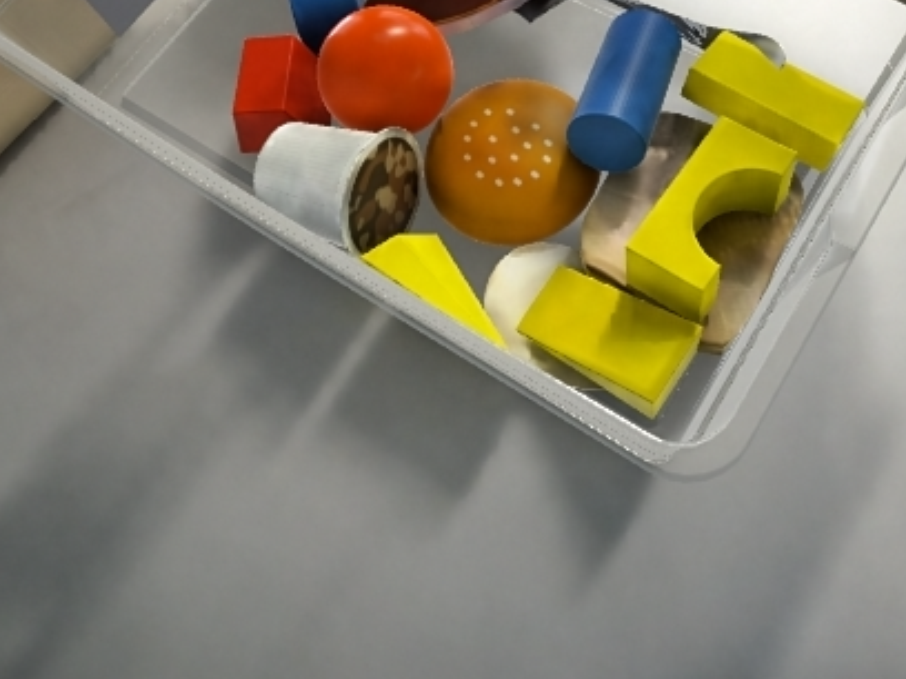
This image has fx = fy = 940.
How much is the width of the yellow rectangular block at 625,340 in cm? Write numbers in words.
three centimetres
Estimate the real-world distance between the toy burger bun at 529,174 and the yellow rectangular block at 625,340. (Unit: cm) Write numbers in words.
seven centimetres
